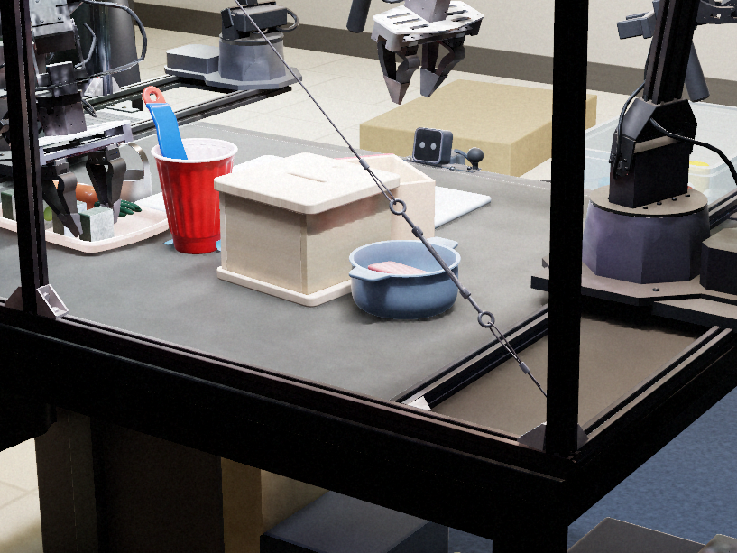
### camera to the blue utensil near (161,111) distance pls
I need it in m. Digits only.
1.94

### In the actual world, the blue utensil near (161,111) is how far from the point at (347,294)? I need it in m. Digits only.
0.32

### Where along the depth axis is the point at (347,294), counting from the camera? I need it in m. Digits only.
1.81

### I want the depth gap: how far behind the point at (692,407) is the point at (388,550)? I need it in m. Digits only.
0.77

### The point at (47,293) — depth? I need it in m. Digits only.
1.70

